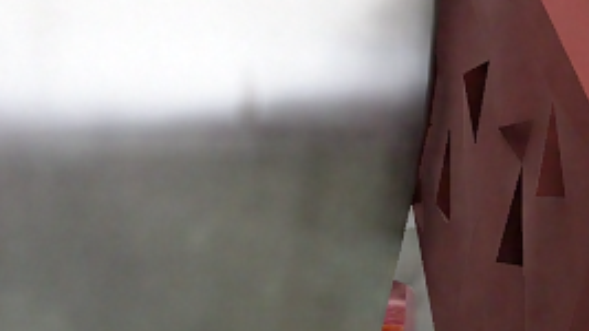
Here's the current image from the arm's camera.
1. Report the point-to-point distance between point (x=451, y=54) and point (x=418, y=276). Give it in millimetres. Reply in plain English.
Roughly 153 mm.
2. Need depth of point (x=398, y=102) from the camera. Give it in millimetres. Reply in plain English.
About 72 mm.
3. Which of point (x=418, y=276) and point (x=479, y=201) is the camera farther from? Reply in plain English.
I think point (x=418, y=276).
